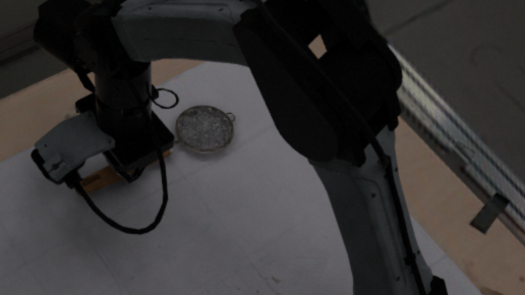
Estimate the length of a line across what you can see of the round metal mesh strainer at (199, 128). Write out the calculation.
Physical size ~ 7.1 cm
Edge pixels: (175, 125), (233, 133)
Apparent size = sqrt((233 - 175)**2 + (133 - 125)**2) = 59 px
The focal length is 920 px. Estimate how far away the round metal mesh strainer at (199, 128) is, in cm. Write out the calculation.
Distance from the camera = focal length * physical size / apparent size = 920 * 7.1 / 59 = 110.7 cm
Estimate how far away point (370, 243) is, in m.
0.773
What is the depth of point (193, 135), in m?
1.088
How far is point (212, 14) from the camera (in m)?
0.731
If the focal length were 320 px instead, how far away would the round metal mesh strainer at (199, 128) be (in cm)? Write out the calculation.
Distance from the camera = focal length * physical size / apparent size = 320 * 7.1 / 59 = 38.5 cm
